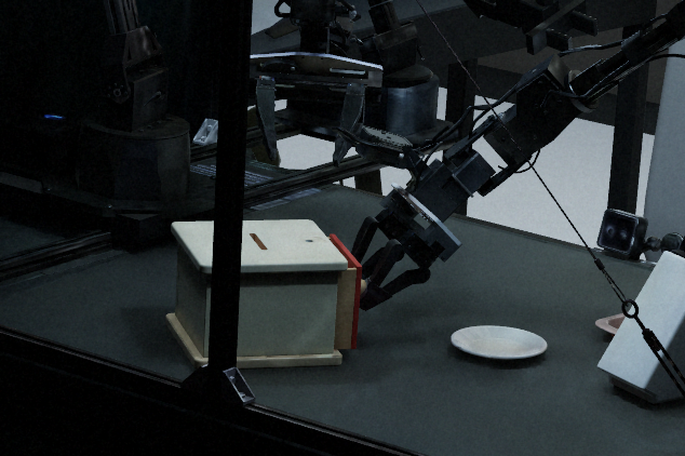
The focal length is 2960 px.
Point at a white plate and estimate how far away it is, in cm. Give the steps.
Position in the image: (535, 345)
Edge pixels: (450, 339), (547, 346)
Span in the image = sqrt((547 - 450)^2 + (346 - 339)^2) = 97 px
Actual span ≈ 10.0 cm
Distance = focal length * actual span / span in the image = 2960 * 10.0 / 97 = 305.2 cm
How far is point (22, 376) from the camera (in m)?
2.943
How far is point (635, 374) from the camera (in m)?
2.921
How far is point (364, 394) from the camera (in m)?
2.907
